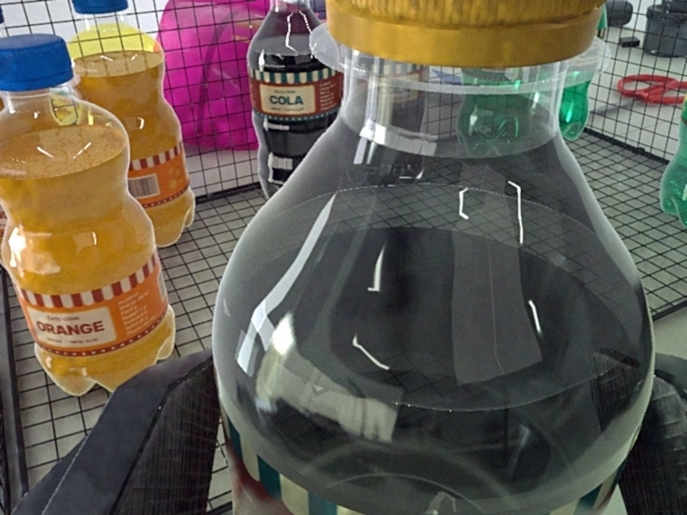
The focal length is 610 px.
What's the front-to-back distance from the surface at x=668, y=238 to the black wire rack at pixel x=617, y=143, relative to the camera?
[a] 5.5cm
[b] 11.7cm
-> [b]
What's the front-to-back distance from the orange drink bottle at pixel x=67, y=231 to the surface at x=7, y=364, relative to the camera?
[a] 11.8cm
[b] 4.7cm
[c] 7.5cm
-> [c]
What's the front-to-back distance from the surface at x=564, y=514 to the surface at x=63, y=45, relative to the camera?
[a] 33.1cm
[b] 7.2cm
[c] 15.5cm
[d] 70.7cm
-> [c]
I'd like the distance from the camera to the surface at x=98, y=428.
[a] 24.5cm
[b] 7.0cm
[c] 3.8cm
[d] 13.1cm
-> [b]
